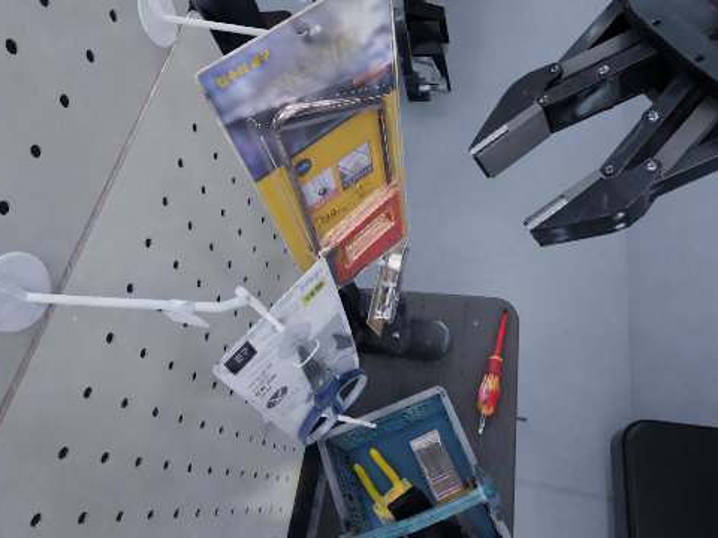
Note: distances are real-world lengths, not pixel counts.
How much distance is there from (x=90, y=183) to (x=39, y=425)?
0.116 meters

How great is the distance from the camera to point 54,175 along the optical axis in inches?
8.37

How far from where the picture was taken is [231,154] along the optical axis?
354mm

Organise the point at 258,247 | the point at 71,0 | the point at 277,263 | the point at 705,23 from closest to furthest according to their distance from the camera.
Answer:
1. the point at 705,23
2. the point at 71,0
3. the point at 258,247
4. the point at 277,263

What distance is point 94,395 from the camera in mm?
243

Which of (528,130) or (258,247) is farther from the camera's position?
(258,247)

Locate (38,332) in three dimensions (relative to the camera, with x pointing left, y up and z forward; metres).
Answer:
(0.144, -0.029, 0.211)

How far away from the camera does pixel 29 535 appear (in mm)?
212

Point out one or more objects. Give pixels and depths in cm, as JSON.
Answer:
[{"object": "blue basket", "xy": [400, 458], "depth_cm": 77.6}, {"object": "yellow handled pliers", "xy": [391, 496], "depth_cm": 75.2}, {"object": "paintbrush", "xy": [437, 480], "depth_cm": 73.6}, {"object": "scissors", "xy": [323, 359], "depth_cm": 29.6}]

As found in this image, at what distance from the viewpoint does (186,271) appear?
0.310 metres

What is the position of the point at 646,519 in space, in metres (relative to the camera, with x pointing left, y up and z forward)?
(-0.671, -0.584, 1.078)

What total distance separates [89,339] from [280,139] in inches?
5.91

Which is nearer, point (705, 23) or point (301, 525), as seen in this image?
point (705, 23)

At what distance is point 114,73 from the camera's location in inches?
9.54

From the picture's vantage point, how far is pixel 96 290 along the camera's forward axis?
0.240 m

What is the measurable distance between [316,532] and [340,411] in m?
0.493

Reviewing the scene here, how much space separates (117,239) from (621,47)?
0.871 ft

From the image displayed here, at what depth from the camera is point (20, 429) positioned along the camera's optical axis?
20.5cm
